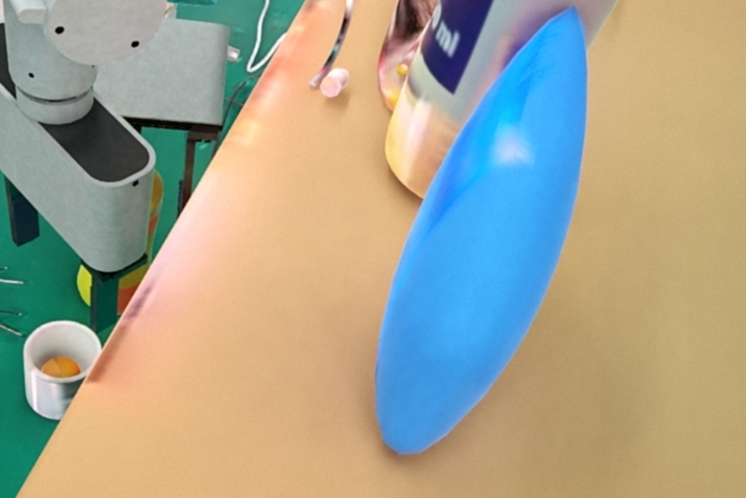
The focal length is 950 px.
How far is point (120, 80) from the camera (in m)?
0.82
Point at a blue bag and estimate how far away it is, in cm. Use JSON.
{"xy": [480, 288], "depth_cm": 30.0}
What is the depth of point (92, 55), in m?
0.46
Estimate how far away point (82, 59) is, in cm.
45.7
